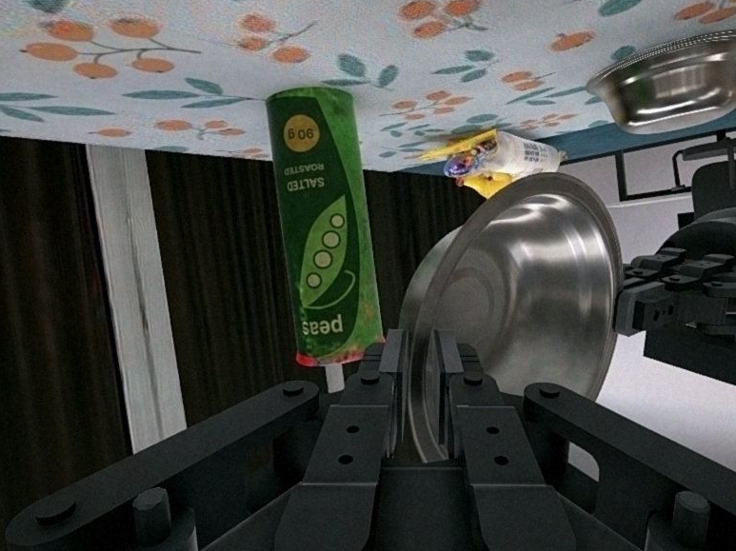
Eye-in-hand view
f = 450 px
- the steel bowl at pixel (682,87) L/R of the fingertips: right
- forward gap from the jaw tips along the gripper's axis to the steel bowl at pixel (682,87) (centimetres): 20
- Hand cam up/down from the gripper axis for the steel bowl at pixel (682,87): up
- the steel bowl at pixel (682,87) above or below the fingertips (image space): above
